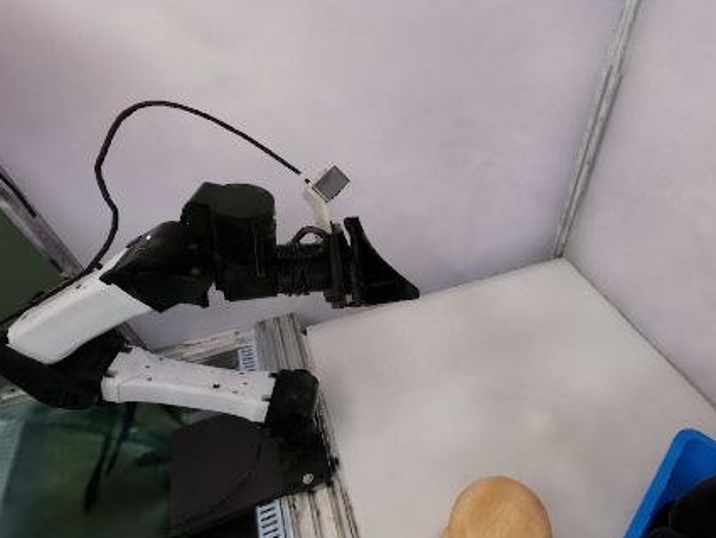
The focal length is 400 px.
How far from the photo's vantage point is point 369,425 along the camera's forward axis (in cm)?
71.9

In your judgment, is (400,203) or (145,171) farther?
(400,203)

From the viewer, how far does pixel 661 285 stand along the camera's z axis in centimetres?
71.9

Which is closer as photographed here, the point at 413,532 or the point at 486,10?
the point at 413,532

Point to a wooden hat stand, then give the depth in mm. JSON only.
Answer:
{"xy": [499, 532], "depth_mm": 371}

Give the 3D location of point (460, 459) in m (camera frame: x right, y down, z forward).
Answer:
(0.191, 0.338, 0.635)

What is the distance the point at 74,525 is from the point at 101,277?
0.479 meters

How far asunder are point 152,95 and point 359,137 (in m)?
0.294

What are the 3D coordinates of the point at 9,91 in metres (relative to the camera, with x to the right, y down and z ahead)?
(-0.396, -0.206, 0.658)

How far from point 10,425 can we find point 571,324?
109.4cm

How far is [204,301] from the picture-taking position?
1.529ft

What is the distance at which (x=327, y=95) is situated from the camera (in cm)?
71.2

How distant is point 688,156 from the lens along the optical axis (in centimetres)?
61.9

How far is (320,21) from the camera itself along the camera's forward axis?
65.1 centimetres

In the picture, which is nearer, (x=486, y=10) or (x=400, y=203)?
(x=486, y=10)

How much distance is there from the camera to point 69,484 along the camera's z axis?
0.751 meters

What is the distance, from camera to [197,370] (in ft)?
2.036

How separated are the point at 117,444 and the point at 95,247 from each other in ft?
1.105
